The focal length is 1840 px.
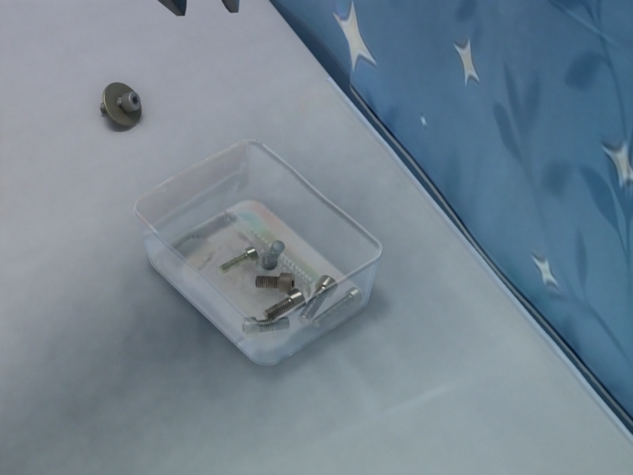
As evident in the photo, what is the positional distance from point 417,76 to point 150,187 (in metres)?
0.195

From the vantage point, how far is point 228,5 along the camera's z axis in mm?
1022

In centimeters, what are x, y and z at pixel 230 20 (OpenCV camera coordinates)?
(-6.4, -16.1, 136.8)

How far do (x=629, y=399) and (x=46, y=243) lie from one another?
39.0 centimetres

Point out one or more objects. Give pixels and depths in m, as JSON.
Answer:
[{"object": "small bolt", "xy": [249, 253], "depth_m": 1.182}, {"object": "washer", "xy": [115, 114], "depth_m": 1.276}]

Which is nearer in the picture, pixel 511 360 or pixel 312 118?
pixel 511 360

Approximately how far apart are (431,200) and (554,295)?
0.427 ft

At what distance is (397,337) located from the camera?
114.8 centimetres

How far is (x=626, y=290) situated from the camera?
105.5 centimetres

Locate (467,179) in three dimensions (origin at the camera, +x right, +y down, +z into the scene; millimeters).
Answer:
(99, -38, 1200)

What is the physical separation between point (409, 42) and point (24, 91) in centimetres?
28.7

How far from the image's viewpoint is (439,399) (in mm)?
1113

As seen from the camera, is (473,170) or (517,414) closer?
(517,414)

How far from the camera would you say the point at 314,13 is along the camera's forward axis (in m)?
1.354

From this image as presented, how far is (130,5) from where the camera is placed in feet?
4.531

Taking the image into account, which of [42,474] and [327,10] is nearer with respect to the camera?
[42,474]

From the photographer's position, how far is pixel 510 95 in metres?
1.089

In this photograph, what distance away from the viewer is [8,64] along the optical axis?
4.378 ft
